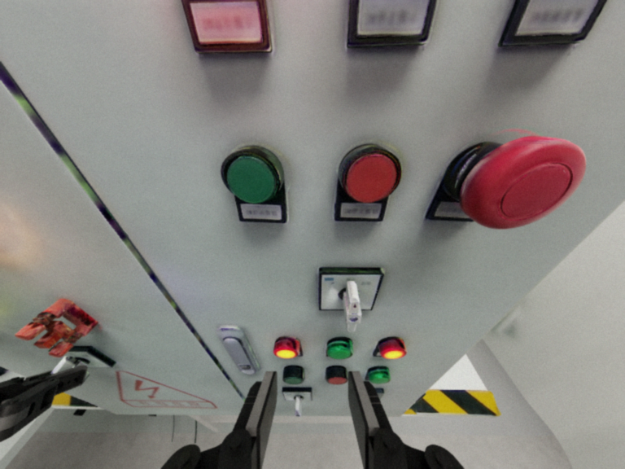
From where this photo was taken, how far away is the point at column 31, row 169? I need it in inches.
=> 4.3 inches
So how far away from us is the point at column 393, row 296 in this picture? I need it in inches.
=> 6.9 inches
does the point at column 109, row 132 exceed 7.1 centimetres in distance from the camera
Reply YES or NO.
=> YES
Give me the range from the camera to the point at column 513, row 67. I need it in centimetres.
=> 8.1 centimetres
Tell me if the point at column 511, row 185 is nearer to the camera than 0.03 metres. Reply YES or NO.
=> NO
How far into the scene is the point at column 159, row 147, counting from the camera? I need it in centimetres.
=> 10.1 centimetres
